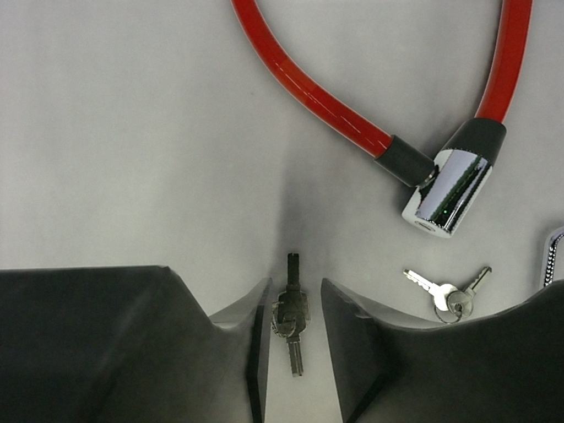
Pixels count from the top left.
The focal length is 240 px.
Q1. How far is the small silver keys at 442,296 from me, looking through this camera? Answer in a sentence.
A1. Judging by eye, the small silver keys at 442,296 are 14.0 cm from the camera.

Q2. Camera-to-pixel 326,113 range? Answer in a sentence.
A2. Measured from the camera, pixel 326,113 is 12.4 cm away.

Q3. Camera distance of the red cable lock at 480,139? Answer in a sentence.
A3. The red cable lock at 480,139 lies at roughly 11.7 cm from the camera.

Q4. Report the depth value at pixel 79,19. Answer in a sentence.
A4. Looking through the camera, pixel 79,19 is about 14.0 cm away.

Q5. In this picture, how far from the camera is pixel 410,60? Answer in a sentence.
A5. In camera coordinates, pixel 410,60 has a depth of 14.0 cm.

